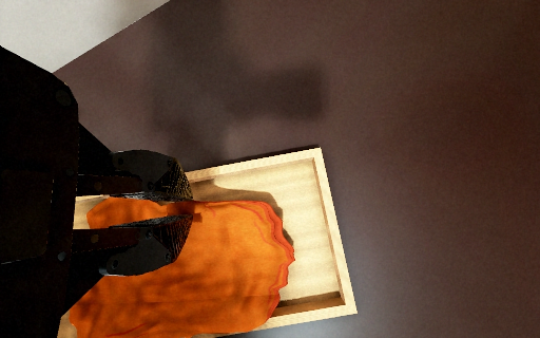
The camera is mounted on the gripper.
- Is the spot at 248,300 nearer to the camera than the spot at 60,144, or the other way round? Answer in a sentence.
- Between the spot at 60,144 and the spot at 248,300, the lens is nearest to the spot at 60,144.
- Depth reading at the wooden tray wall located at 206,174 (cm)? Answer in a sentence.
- The camera is separated from the wooden tray wall located at 206,174 by 22.1 centimeters.
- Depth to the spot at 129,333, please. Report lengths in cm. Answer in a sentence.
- The distance between the lens and the spot at 129,333 is 19.8 centimeters.
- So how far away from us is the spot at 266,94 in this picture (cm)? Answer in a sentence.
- The spot at 266,94 appears at a camera distance of 25.8 centimeters.
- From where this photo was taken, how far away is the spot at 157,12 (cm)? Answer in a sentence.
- The range from the camera to the spot at 157,12 is 28.3 centimeters.
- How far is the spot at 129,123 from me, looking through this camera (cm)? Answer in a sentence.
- Looking through the camera, the spot at 129,123 is about 26.1 centimeters away.
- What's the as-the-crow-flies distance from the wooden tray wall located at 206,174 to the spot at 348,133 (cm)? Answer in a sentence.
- The segment joining the wooden tray wall located at 206,174 and the spot at 348,133 has a length of 15.7 centimeters.
